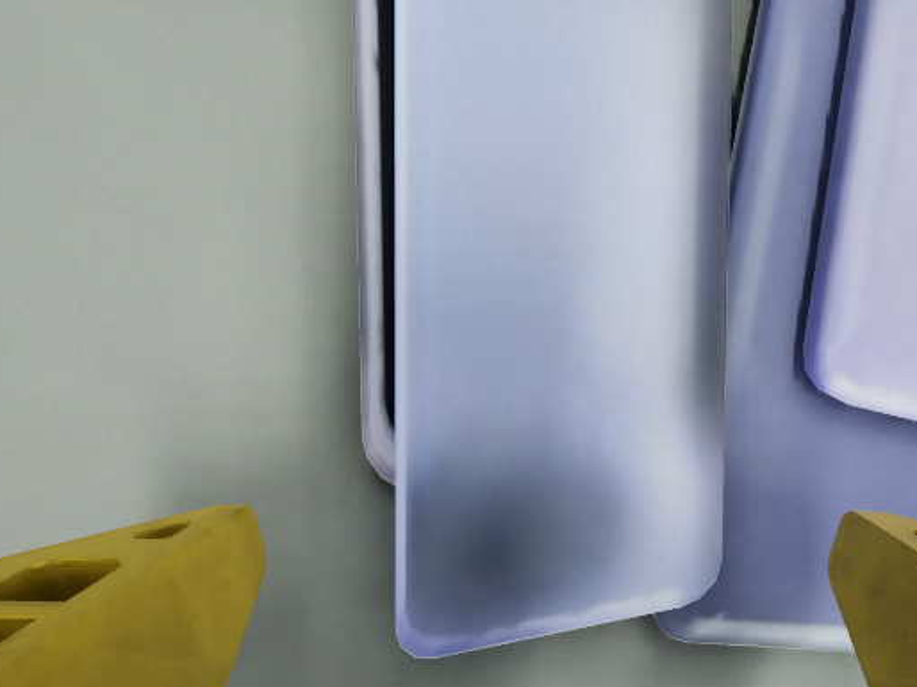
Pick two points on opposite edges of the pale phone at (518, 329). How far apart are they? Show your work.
Physical size ≈ 6.6 cm
Endpoints: (396, 329), (725, 329)
Size in the image = 725 − 396 = 329 px
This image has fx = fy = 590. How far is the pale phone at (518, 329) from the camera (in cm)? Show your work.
Depth = focal length × physical size / size in the image = 590 × 6.6 / 329 = 11.8 cm
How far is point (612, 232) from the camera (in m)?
0.12
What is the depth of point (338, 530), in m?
0.15
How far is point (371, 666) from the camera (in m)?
0.16
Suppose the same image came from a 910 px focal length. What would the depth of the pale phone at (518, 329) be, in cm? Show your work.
Depth = focal length × physical size / size in the image = 910 × 6.6 / 329 = 18.3 cm
